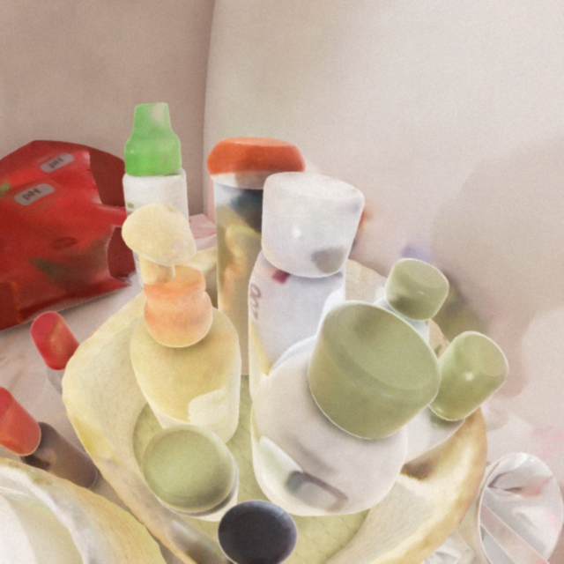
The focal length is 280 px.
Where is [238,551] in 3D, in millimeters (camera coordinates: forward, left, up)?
(37, 9, -55)

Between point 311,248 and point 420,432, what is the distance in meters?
0.079

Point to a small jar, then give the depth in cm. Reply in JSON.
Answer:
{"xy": [189, 457], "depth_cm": 6.7}

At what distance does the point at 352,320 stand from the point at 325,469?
0.042 metres

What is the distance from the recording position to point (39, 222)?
0.168m

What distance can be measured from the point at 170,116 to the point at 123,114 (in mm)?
64

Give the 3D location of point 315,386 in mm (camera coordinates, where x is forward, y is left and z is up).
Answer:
(66, -8, -26)

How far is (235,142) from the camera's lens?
108mm

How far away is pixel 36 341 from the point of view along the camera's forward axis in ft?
0.298

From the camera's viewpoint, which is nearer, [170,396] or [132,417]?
[170,396]

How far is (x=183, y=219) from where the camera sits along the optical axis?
0.250 ft

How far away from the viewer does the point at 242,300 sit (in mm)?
146

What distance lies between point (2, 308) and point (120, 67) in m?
0.298

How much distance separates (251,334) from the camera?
129 millimetres

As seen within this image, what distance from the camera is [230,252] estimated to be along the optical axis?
0.430 ft

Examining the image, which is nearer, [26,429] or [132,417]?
[26,429]

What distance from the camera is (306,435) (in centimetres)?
6.6

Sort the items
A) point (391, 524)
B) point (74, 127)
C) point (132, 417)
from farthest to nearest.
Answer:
1. point (74, 127)
2. point (132, 417)
3. point (391, 524)
